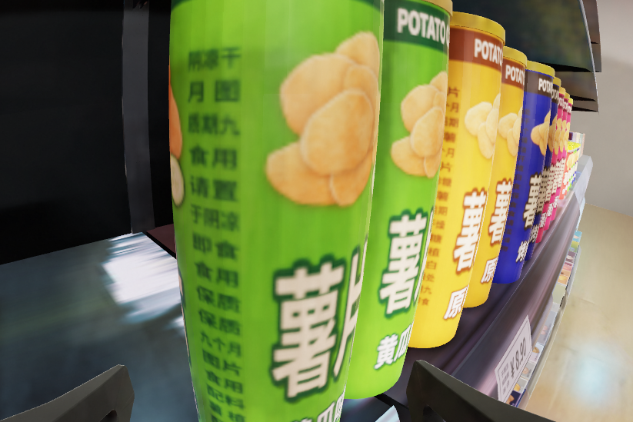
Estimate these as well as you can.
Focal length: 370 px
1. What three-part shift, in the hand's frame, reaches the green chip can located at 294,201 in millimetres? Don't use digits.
Eight millimetres to the right; fifty-six millimetres up; eight millimetres forward.
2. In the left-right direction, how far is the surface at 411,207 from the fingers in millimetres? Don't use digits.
Sixty-one millimetres to the right.
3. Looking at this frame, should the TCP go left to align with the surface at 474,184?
No.
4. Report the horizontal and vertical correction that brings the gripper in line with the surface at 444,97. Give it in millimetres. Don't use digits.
Seventy-seven millimetres to the right; eighty-five millimetres up.
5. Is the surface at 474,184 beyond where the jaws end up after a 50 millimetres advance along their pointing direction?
Yes.
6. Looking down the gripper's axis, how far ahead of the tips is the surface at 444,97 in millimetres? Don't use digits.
Seventy-four millimetres.
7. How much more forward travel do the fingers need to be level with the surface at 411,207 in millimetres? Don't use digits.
Sixty-three millimetres.
